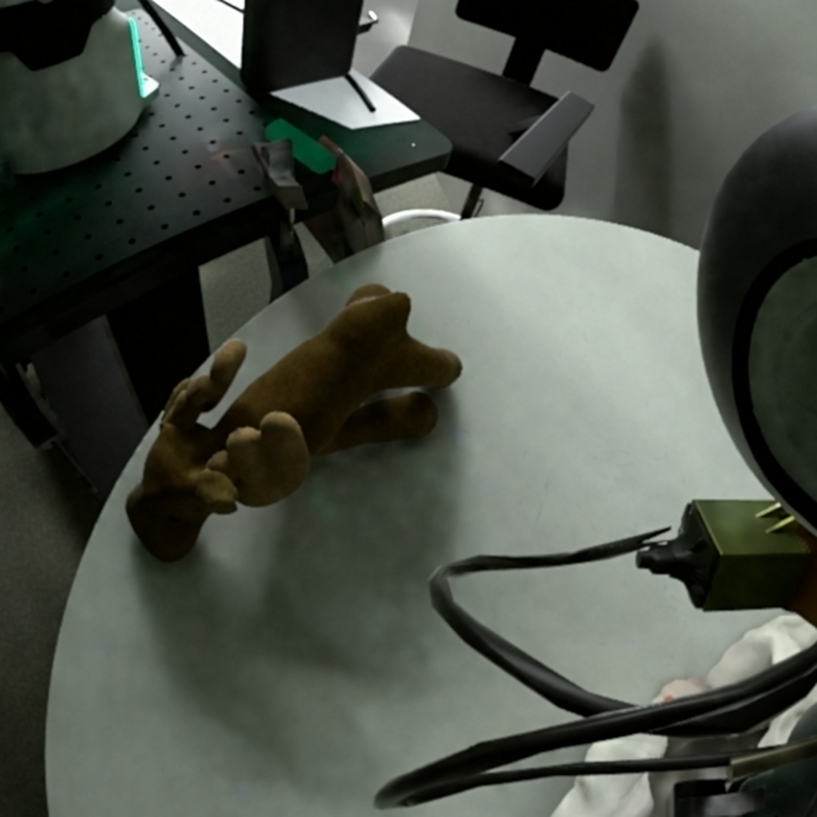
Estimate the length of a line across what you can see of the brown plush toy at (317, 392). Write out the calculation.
Real size ~ 15.9 cm
Endpoints: (135, 484), (421, 341)
Size in the image = sqrt((421 - 135)**2 + (484 - 341)**2) = 320 px
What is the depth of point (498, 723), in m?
0.269
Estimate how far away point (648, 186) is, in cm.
112.4
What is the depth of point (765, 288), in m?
0.077
